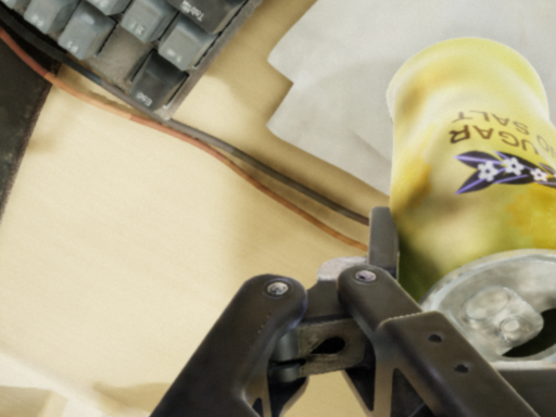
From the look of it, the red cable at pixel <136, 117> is 27.5 centimetres from the camera.
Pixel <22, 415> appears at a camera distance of 52.7 centimetres.
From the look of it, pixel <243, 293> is 11.4 centimetres from the camera.
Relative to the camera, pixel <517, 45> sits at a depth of 22.0 centimetres.
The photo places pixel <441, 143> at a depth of 13.8 centimetres.
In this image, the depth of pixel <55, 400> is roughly 46.3 centimetres.
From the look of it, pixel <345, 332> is 11.7 centimetres from the camera.
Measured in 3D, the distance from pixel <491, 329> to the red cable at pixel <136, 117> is 20.3 centimetres.
